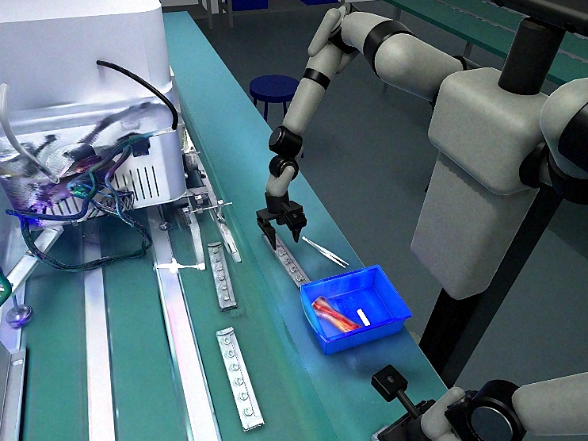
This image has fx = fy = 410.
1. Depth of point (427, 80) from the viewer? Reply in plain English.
From where the picture was taken, point (427, 80) is about 69.3 centimetres away.
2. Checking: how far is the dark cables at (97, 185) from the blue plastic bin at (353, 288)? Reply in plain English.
Measured in 3D, the distance from the dark cables at (97, 185) to the blue plastic bin at (353, 288) is 61.7 centimetres.
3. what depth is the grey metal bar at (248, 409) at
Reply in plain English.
From where the picture was taken, the grey metal bar at (248, 409) is about 76.9 centimetres away.
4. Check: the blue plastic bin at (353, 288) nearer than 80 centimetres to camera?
No
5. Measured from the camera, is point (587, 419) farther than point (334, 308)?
No
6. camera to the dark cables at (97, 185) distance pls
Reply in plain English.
The dark cables at (97, 185) sits 87.2 centimetres from the camera.
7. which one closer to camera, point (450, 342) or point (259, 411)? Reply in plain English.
Between point (450, 342) and point (259, 411), the one more in the foreground is point (259, 411).
